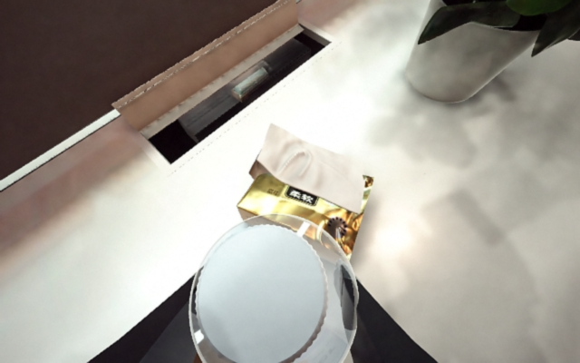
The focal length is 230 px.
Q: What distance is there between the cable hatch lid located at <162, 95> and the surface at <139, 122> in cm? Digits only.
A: 5.5
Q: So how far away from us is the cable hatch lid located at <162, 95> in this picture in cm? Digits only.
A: 35.9
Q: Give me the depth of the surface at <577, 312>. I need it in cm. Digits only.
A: 25.6
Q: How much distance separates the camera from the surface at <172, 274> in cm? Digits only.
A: 27.7
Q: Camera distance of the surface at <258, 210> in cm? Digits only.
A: 25.0
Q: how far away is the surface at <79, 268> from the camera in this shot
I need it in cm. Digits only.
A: 28.1
